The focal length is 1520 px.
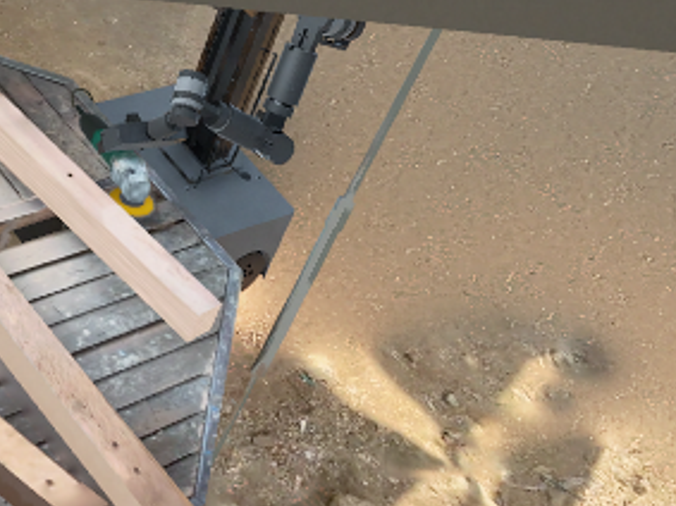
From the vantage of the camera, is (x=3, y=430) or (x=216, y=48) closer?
(x=3, y=430)

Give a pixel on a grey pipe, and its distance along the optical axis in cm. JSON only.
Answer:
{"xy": [304, 280], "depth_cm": 328.3}

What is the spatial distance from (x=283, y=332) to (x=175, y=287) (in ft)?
1.199

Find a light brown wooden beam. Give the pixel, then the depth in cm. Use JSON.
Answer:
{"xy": [13, 461], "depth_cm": 260.5}

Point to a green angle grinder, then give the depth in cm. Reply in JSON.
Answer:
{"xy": [137, 180], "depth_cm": 321.7}

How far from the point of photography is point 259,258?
4.131 metres

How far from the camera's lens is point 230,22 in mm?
3816

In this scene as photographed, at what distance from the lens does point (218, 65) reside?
389.4 centimetres

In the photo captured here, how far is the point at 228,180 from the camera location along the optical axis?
4.057 metres

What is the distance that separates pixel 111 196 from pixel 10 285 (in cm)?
43.2

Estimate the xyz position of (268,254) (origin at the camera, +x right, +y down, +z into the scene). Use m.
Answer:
(-0.189, 0.003, 4.138)

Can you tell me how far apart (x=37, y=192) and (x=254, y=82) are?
0.899 m

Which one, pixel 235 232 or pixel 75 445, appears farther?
pixel 235 232

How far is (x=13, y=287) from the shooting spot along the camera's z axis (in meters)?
2.887

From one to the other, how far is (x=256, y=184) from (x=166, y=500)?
1.542m

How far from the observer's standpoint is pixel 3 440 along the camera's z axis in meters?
2.630

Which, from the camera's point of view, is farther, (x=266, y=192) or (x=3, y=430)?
(x=266, y=192)

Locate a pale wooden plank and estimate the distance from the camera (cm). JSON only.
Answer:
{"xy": [163, 282], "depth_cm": 302.7}

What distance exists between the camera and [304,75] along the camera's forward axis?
126.51 inches

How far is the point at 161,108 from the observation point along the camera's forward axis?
4.172 meters

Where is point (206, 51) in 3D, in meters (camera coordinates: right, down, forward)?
(-0.333, -0.511, 3.857)
